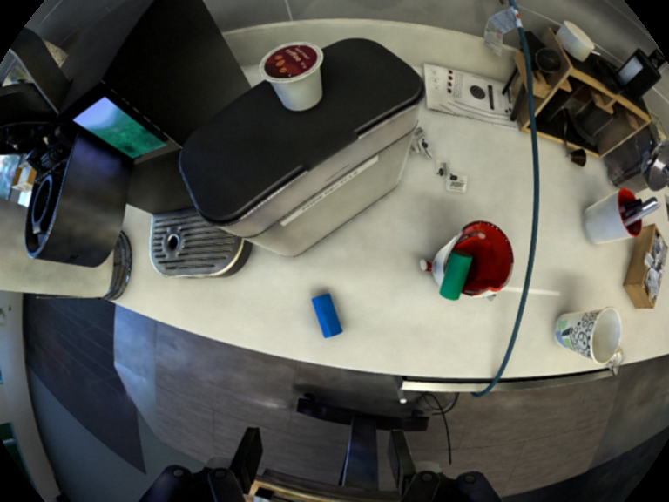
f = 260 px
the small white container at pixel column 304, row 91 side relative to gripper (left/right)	left
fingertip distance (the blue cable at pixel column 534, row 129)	39.5 centimetres
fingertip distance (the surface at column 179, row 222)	41.0 centimetres
